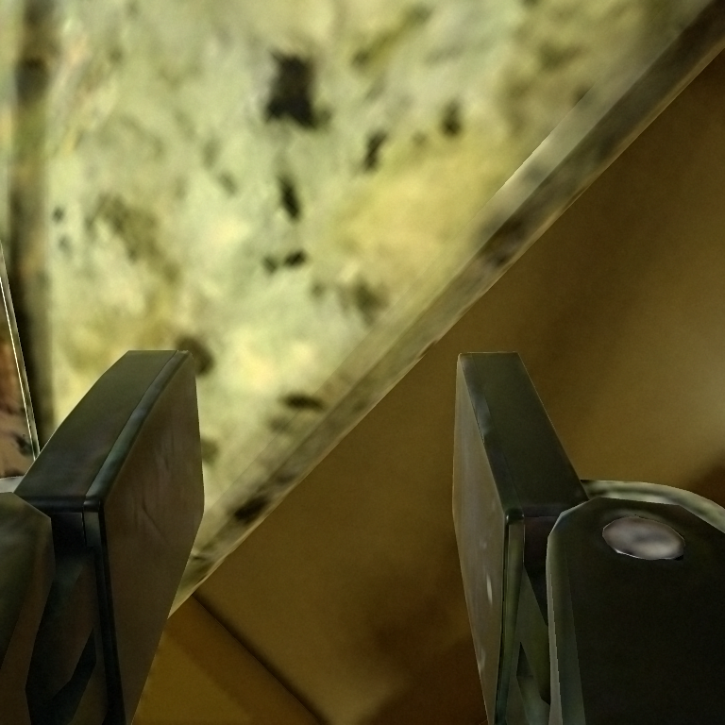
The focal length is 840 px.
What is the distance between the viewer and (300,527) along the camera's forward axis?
396mm

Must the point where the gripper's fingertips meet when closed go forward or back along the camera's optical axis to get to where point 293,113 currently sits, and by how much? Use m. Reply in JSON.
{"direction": "forward", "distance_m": 0.044}

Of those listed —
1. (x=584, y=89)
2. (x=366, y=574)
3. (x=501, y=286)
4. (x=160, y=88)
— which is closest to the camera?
(x=584, y=89)

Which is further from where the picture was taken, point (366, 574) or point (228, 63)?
point (366, 574)

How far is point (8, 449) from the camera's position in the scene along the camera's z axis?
19.3 cm

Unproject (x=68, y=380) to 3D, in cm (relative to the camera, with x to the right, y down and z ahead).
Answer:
(-6.4, 0.4, 18.5)

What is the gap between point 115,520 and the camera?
0.07 m

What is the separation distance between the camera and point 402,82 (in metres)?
0.14

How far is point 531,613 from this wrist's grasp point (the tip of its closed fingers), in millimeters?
45

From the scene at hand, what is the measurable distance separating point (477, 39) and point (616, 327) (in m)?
0.20

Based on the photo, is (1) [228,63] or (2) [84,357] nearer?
(1) [228,63]

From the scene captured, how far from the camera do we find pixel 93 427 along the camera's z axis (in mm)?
72

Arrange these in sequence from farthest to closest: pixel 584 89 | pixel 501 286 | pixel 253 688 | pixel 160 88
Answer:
pixel 253 688 > pixel 501 286 > pixel 160 88 > pixel 584 89

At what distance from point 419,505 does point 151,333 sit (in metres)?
0.22

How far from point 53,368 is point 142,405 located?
0.388 feet

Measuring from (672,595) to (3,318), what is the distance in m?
0.16

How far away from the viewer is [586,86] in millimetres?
126

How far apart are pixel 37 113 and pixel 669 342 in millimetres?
227

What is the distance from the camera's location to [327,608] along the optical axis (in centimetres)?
40.7

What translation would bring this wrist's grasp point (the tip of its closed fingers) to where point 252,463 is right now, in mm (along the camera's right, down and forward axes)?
(-18, 13, 74)

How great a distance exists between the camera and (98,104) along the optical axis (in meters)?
0.16

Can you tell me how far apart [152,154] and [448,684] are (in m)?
0.31

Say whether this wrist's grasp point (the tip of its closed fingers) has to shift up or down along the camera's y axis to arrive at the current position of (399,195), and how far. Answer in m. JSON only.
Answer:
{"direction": "up", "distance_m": 0.036}

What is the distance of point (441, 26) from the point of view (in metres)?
0.13

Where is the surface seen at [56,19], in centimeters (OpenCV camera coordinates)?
(-5.6, -6.3, 15.5)

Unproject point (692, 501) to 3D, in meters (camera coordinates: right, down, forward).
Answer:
(0.027, 0.011, 0.068)

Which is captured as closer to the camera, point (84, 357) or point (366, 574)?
point (84, 357)
